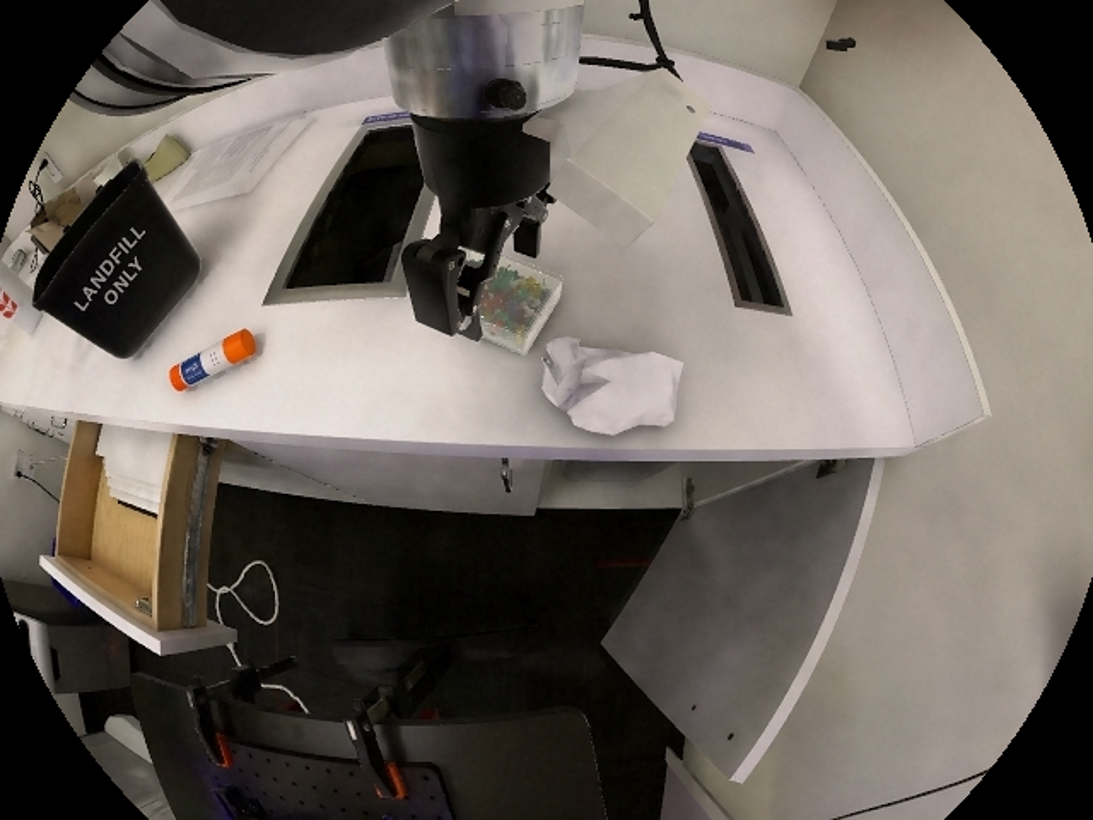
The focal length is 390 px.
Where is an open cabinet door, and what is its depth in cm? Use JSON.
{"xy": [730, 593], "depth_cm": 49.8}
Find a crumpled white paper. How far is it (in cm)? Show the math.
Pixel: (648, 395)
Edge pixels: (543, 377), (676, 401)
Apparent span = √((676 - 543)² + (401 - 377)²) = 135 px
Physical span ≈ 9.6 cm
Depth = focal length × physical span / apparent span = 390 × 9.6 / 135 = 27.7 cm
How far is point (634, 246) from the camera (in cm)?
36.0
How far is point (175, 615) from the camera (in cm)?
28.6
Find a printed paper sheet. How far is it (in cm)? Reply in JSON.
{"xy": [251, 164], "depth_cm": 41.7}
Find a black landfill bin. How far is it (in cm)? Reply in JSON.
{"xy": [116, 310], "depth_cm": 23.4}
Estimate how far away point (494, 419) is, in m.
0.290
